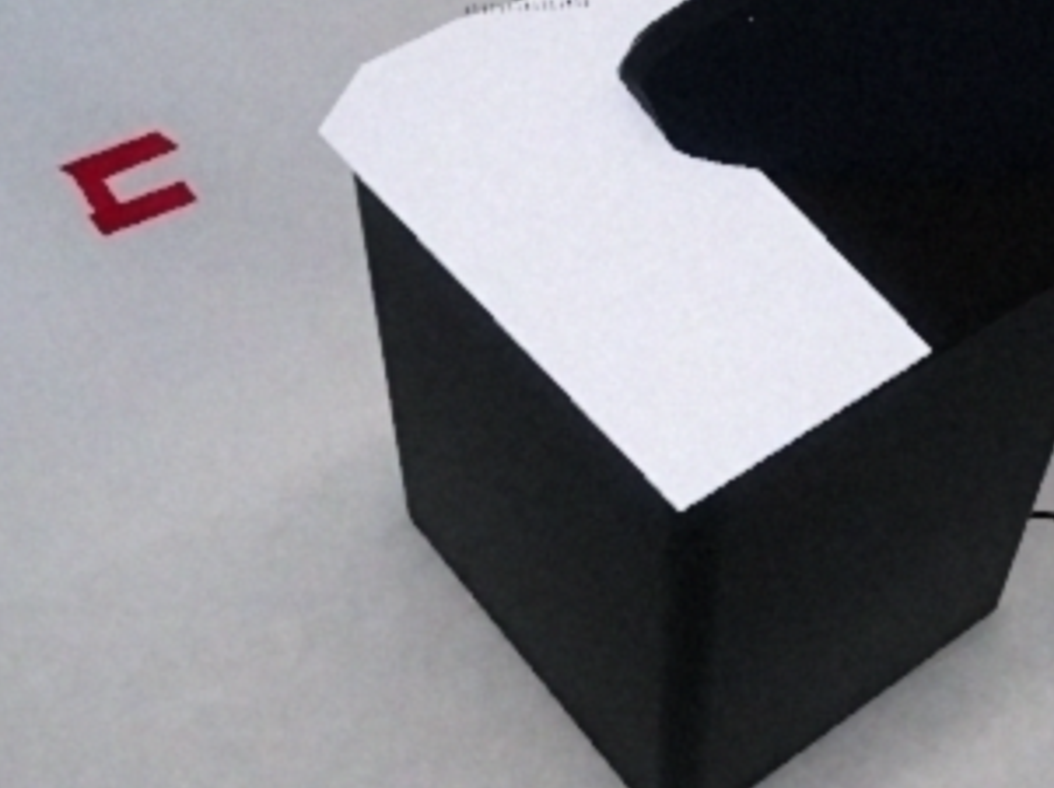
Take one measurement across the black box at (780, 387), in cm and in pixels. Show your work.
True size ~ 70.0 cm
Edge pixels: (472, 7), (973, 626)
Apparent size = sqrt((973 - 472)**2 + (626 - 7)**2) = 796 px
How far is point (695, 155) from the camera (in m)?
1.05
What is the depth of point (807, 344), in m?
0.93
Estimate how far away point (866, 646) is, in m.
1.21
